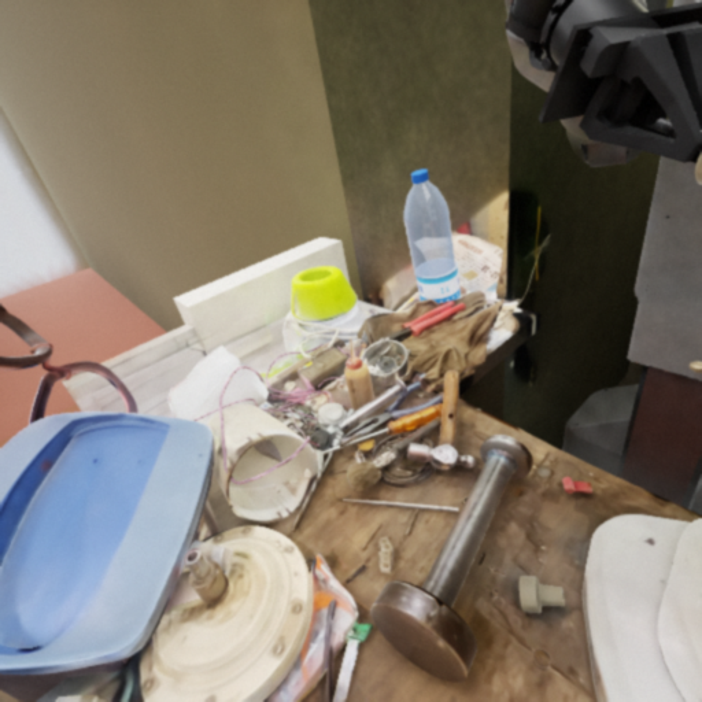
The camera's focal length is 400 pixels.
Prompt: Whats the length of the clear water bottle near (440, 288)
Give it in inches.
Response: The estimate for the length of the clear water bottle near (440, 288) is 9.2 inches.

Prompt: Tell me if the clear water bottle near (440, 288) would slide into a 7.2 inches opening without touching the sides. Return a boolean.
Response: true

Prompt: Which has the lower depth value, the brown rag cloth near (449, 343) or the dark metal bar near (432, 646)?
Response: Between the brown rag cloth near (449, 343) and the dark metal bar near (432, 646), the lens is nearest to the dark metal bar.

